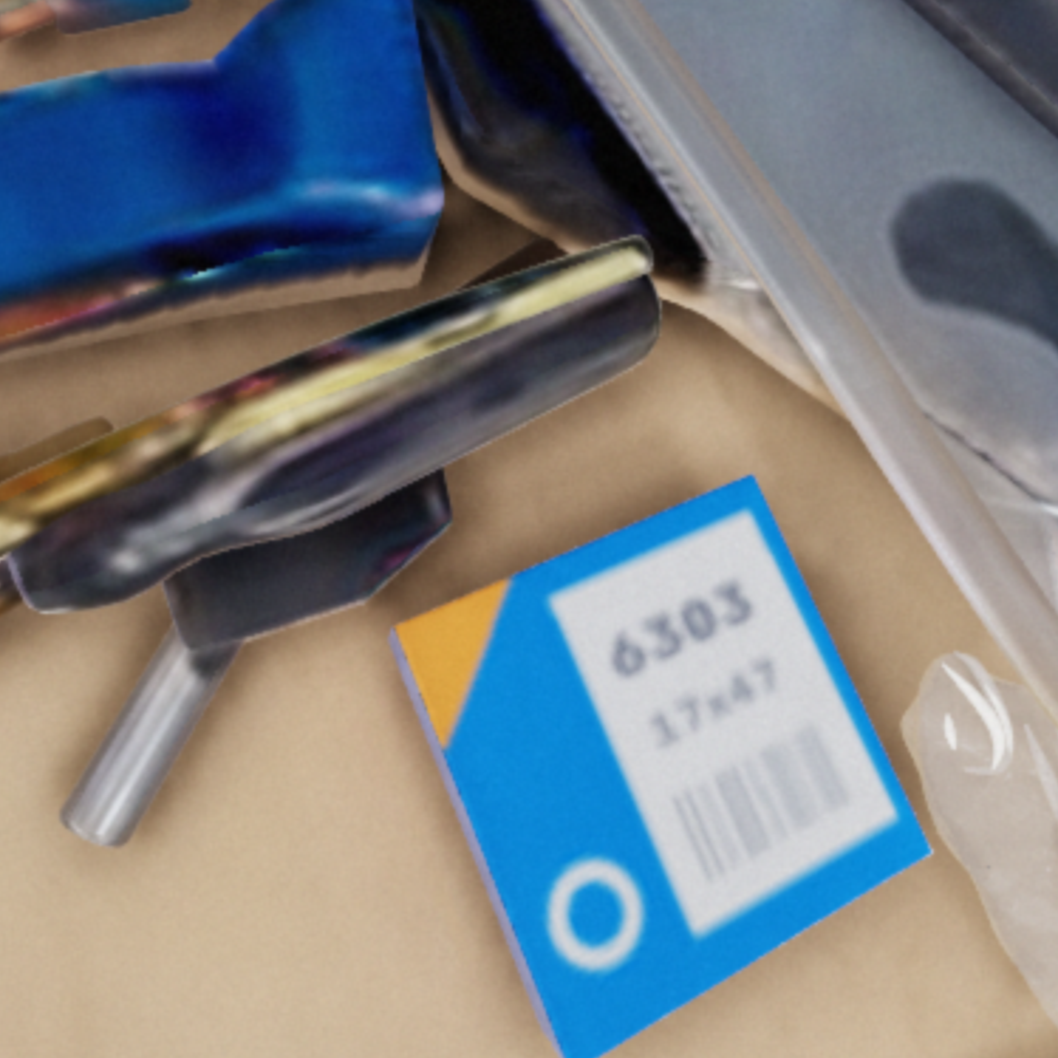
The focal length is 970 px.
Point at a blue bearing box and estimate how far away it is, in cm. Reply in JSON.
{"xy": [652, 770], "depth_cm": 10.9}
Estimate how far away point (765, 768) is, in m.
0.11
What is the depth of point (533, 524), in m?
0.13
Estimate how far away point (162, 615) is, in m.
0.12
